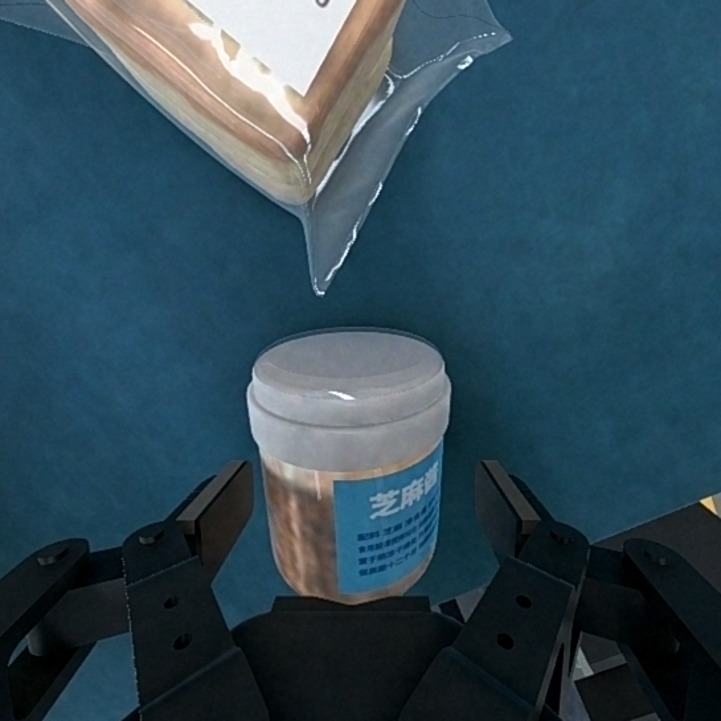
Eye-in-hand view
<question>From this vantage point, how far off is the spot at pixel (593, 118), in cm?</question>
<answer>12.3 centimetres.</answer>
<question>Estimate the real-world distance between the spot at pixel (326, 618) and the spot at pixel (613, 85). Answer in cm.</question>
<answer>19.6 centimetres.</answer>
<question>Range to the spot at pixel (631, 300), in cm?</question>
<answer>14.5 centimetres.</answer>
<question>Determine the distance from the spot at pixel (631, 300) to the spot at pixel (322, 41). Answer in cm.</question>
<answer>16.0 centimetres.</answer>
